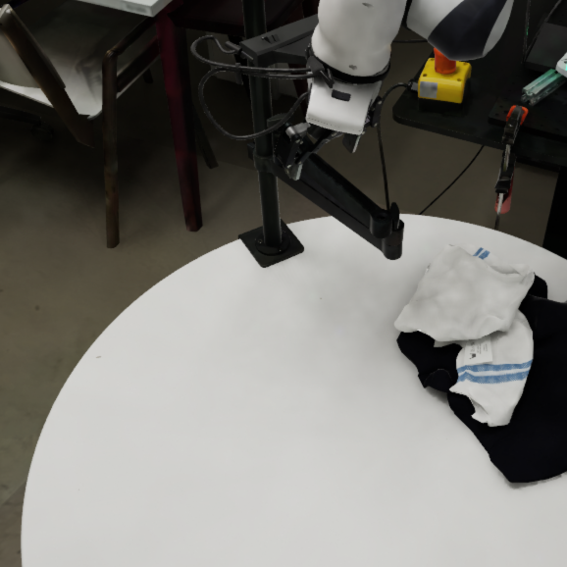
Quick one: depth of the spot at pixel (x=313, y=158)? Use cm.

109.2 cm.

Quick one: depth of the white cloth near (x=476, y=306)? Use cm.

110.9 cm.

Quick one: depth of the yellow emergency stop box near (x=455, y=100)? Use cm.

128.9 cm.

